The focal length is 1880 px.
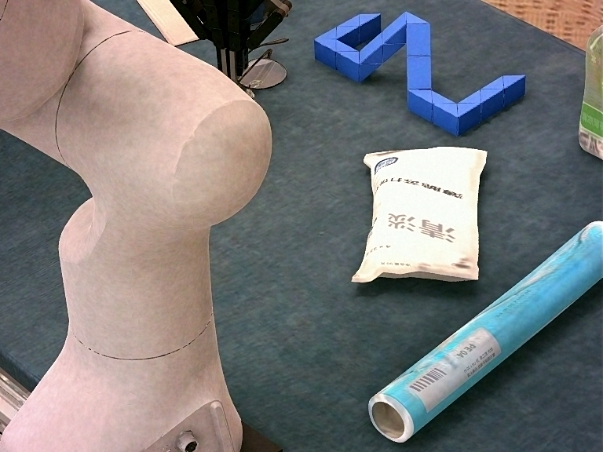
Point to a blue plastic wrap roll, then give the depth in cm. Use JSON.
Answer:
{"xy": [389, 414], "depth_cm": 153.6}

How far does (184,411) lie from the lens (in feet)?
4.682

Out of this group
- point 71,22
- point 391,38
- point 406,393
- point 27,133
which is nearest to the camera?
point 71,22

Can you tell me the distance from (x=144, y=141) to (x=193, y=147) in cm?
3.5

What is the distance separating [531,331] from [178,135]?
47.9 cm

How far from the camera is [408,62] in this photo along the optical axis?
187.6cm

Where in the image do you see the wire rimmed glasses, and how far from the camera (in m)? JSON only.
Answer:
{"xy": [264, 73], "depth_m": 1.946}

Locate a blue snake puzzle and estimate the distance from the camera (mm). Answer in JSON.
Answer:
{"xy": [418, 49], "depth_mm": 1877}

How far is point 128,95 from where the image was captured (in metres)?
1.245

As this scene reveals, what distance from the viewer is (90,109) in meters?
1.258

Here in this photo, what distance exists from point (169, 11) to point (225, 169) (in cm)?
84.4

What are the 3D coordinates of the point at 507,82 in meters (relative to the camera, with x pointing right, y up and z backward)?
(0.206, 0.143, -1.877)

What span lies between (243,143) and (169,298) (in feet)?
0.582

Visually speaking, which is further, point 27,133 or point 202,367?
point 202,367

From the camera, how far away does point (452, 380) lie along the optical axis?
1.524 meters

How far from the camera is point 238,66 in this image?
187.3 cm

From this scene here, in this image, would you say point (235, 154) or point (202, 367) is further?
point (202, 367)

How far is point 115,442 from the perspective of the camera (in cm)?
140.7

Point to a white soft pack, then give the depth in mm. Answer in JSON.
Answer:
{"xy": [429, 235], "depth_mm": 1684}

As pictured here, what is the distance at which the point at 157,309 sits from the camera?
1368 mm

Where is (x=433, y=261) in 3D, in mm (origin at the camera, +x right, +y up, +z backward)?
(117, -32, -1661)
